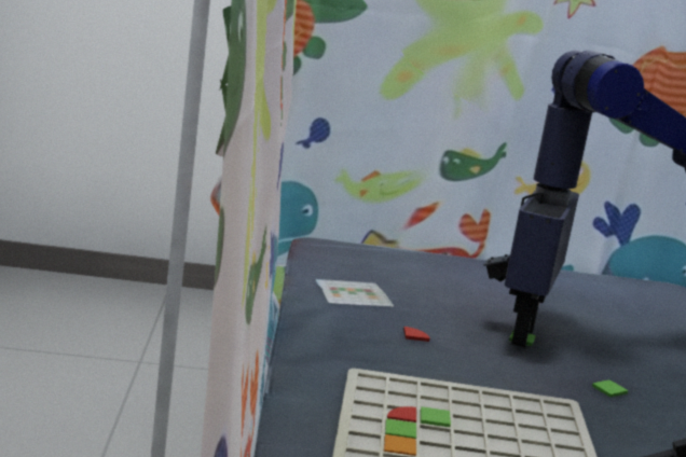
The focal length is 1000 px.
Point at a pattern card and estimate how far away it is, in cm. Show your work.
Pixel: (346, 288)
Edges: (323, 291), (385, 294)
Size in pixels = sqrt((385 - 323)^2 + (294 - 291)^2) = 62 px
Real size: about 7.5 cm
Depth = focal length * real size / size in pixels = 1000 * 7.5 / 62 = 121.0 cm
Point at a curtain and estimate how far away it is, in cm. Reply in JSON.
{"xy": [242, 219], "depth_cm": 45.4}
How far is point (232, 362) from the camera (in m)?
0.455
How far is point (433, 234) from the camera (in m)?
1.408
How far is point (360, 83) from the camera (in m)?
1.365
